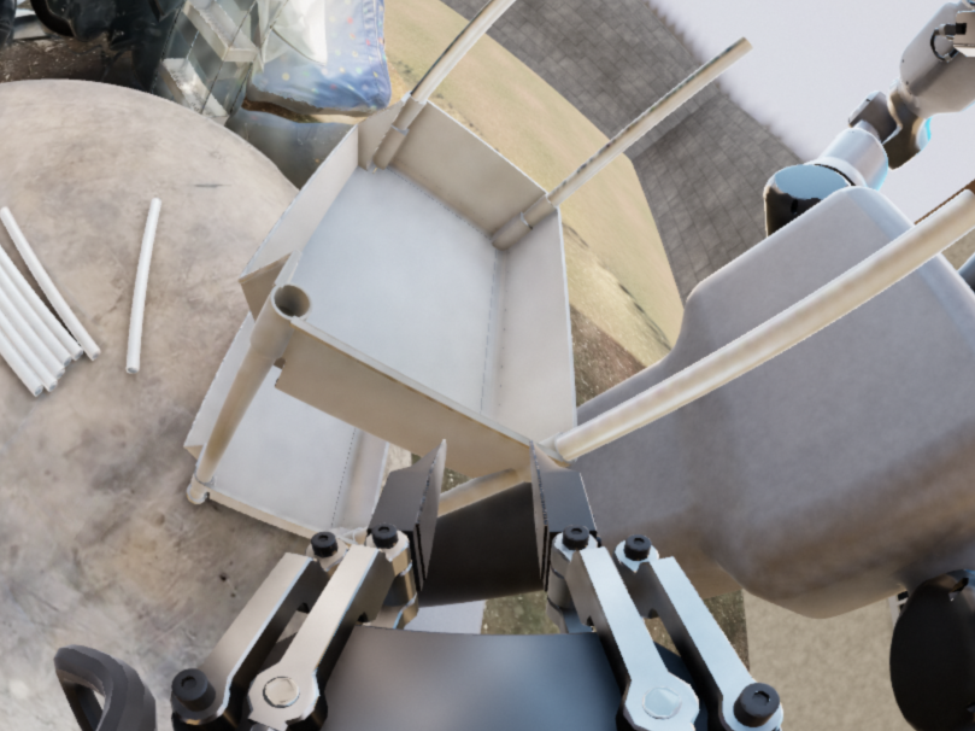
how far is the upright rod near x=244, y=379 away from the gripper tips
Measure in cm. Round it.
12 centimetres
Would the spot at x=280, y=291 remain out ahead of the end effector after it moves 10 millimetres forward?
Yes
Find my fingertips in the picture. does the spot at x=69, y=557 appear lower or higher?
Lower
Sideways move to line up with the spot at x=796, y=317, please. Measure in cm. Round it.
12 centimetres right
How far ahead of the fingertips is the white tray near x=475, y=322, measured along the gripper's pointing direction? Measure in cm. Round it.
20 centimetres
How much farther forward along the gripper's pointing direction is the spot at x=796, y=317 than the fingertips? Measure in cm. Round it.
1 centimetre
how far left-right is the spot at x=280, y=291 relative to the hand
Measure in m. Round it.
0.08 metres left
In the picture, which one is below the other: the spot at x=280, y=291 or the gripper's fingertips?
The gripper's fingertips
